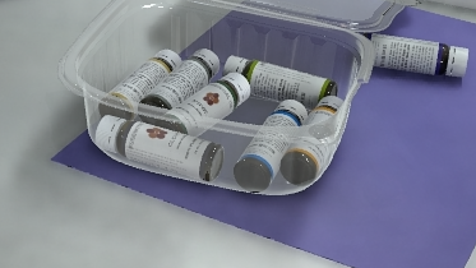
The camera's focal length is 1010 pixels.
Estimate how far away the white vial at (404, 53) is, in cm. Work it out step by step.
Actual size ≈ 2.3 cm
Edges: (402, 69), (406, 38)
Size in the image = √((406 - 402)² + (69 - 38)²) = 31 px
Distance = focal length · actual size / size in the image = 1010 · 2.3 / 31 = 74.9 cm
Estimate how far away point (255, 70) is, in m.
0.688
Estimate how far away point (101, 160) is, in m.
0.632
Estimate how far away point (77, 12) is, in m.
0.805
